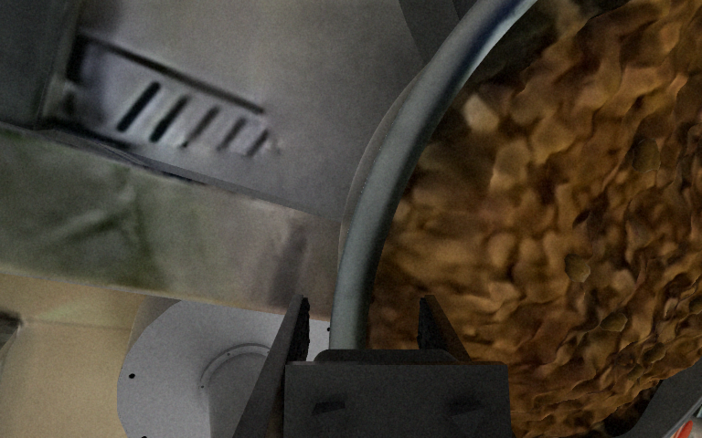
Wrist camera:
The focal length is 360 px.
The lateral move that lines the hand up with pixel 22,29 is 17.1 centimetres left.
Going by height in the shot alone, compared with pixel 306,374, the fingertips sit higher.
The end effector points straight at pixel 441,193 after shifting 3.5 centimetres right and 5.1 centimetres up.
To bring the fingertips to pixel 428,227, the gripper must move 3.1 centimetres right, 3.4 centimetres up and 2.5 centimetres forward.
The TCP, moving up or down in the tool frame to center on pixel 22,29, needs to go 12.7 centimetres up.
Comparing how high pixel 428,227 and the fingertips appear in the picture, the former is higher.
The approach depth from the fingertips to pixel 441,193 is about 2.1 centimetres.
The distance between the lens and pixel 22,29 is 18.4 centimetres.
